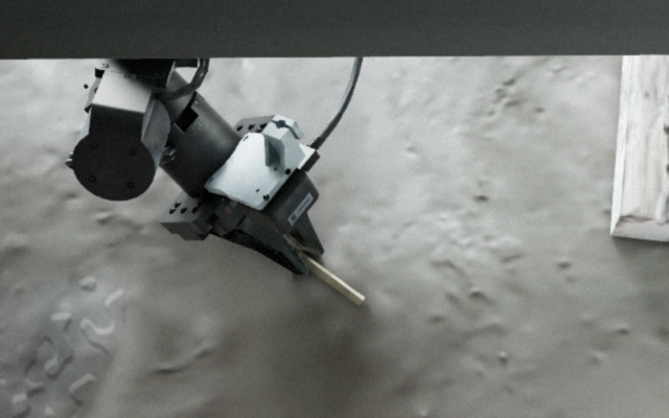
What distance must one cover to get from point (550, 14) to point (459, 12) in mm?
32

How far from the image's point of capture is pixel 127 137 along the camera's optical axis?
5.078ft

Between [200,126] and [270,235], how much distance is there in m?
0.095

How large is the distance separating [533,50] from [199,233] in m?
0.830

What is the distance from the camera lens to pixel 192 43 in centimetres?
82.1

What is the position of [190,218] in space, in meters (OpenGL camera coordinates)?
(-0.101, -0.007, -1.635)

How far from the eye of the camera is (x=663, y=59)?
1.739 meters

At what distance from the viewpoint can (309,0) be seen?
0.793 metres

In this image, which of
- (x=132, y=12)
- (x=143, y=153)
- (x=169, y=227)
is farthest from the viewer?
(x=169, y=227)

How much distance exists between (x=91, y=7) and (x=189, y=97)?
2.751 feet

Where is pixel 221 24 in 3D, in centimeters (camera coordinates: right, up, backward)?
(-3.9, 6.4, -80.8)

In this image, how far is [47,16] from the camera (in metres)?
0.800

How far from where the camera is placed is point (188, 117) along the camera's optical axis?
64.59 inches

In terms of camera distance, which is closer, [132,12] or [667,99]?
[132,12]

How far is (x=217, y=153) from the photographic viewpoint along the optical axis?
1.639m

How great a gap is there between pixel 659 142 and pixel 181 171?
0.352 metres

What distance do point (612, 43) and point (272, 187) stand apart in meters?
0.775

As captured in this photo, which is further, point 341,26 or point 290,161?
point 290,161

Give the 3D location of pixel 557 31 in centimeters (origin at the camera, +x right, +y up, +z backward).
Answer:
(7.8, 6.2, -81.8)

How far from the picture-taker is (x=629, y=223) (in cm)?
169.9

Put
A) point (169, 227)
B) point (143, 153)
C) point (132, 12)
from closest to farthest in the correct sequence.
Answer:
point (132, 12) < point (143, 153) < point (169, 227)

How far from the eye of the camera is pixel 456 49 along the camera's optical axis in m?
0.829

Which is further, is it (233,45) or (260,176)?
(260,176)
